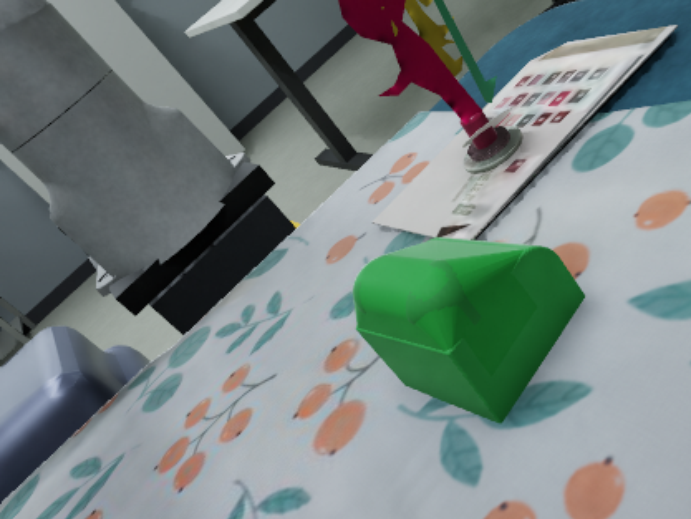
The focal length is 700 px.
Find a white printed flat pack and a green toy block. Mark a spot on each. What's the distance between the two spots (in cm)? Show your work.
White printed flat pack: pixel (564, 78), depth ≈ 44.3 cm
Green toy block: pixel (519, 300), depth ≈ 26.9 cm
Difference across the image ≈ 14.0 cm
Depth difference = 44.3 − 26.9 = 17.4 cm
Distance = √(difference across the image² + depth difference²) = √(14.0² + 17.4²) = 22.3 cm
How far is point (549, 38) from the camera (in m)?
0.520
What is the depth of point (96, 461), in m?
0.446
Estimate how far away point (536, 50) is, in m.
0.519
